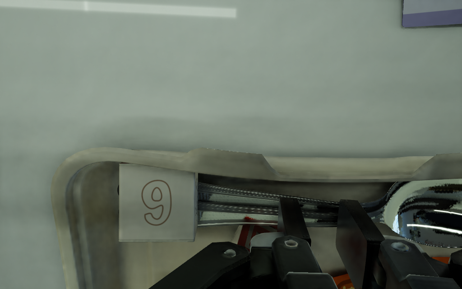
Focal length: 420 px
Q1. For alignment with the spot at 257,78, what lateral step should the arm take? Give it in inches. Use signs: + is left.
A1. 0.9

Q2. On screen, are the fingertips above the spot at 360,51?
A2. no

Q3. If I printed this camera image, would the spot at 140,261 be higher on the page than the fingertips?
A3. no

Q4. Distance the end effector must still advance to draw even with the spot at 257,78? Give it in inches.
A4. 0.7

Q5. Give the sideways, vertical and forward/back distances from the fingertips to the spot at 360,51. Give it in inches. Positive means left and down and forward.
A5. [-0.7, -2.7, 0.6]

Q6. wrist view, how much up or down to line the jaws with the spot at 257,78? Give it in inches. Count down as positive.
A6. -2.2

